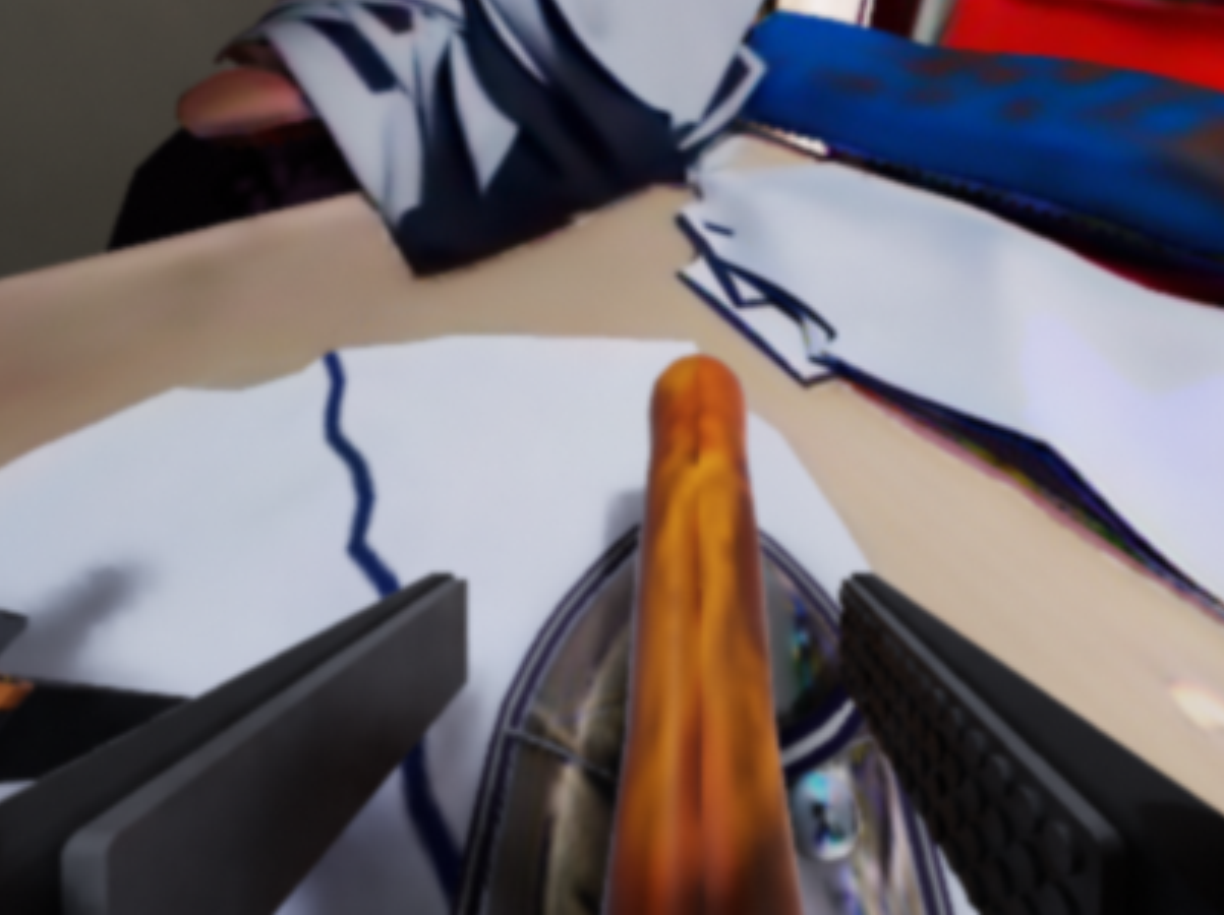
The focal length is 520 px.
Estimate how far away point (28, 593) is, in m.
0.23
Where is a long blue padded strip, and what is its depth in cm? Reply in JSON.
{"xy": [1146, 123], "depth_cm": 37.4}
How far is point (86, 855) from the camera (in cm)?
3.8
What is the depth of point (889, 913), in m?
0.13
